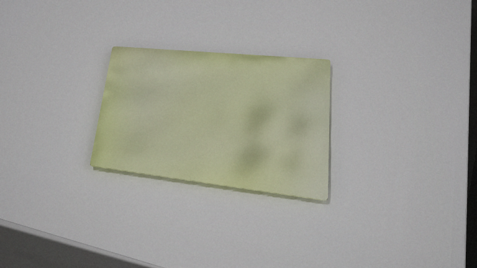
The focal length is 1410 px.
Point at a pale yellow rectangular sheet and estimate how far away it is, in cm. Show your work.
Pixel: (239, 144)
Endpoints: (102, 97), (329, 130)
Apparent size = sqrt((329 - 102)^2 + (130 - 97)^2) = 229 px
Real size ≈ 7.3 cm
Depth = focal length * real size / apparent size = 1410 * 7.3 / 229 = 44.9 cm
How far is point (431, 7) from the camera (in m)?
0.491
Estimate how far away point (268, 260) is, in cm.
39.8
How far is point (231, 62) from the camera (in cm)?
46.2
